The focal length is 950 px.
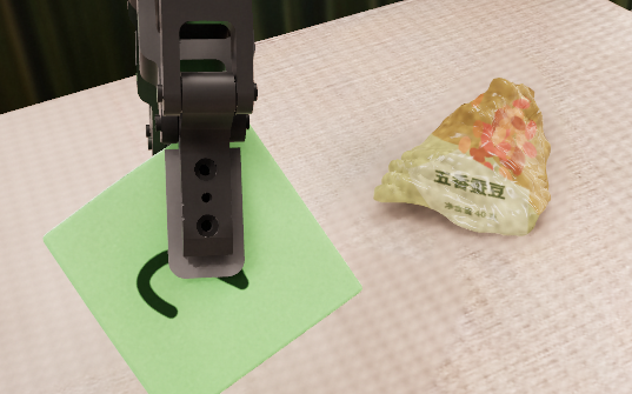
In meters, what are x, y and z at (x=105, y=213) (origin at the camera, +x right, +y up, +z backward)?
(-0.060, -0.005, -0.271)

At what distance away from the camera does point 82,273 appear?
0.269 metres

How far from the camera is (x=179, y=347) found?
0.900ft

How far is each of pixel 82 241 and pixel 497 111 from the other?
1.066 ft

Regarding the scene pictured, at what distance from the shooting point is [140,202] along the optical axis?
0.896 feet

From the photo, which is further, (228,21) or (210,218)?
(210,218)

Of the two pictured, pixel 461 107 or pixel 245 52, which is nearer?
pixel 245 52

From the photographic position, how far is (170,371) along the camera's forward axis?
0.897ft

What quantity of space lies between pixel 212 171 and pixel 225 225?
0.052 feet

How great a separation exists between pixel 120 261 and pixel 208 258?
25 millimetres

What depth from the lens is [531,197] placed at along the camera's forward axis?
1.657 ft

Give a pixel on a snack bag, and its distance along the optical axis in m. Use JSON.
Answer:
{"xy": [505, 169], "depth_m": 0.512}

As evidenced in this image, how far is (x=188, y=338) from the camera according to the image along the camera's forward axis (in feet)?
0.902

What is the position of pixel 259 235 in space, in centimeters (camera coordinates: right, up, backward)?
(-1.7, -1.1, -28.0)

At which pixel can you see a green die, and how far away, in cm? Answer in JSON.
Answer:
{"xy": [167, 315], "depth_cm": 27.4}

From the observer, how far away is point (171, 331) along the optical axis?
0.899 ft

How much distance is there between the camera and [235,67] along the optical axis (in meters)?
0.254

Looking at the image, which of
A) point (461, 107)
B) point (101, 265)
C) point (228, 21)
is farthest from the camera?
point (461, 107)
